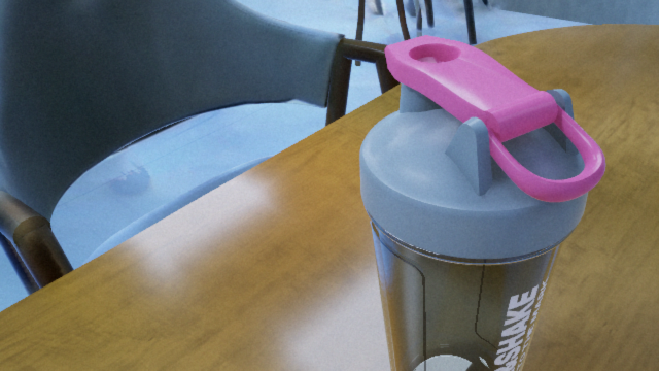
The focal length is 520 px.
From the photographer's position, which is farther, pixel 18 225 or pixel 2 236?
pixel 2 236

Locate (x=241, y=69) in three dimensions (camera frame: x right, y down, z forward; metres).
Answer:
(-0.135, -0.177, 0.796)

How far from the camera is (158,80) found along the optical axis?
0.76 meters

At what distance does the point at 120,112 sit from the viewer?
2.409ft

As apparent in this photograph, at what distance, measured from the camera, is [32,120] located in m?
0.62

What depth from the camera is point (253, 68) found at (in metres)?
0.79

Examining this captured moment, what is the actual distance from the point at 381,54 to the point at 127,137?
0.38 m

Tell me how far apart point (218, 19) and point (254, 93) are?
0.12m

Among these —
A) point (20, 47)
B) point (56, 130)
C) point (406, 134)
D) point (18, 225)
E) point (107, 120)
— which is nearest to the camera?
point (406, 134)

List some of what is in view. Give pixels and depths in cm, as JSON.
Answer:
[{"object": "shaker bottle", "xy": [442, 308], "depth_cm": 21.0}]

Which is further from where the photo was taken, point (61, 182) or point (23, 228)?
point (61, 182)

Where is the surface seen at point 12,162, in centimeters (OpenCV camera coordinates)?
(-34.6, -2.5, 56.8)

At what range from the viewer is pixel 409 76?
202 millimetres

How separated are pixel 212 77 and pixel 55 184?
10.93 inches

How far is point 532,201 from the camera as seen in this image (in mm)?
175

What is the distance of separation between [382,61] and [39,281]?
0.47m

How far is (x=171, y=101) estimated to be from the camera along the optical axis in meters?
0.79

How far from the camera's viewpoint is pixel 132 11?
0.71 metres
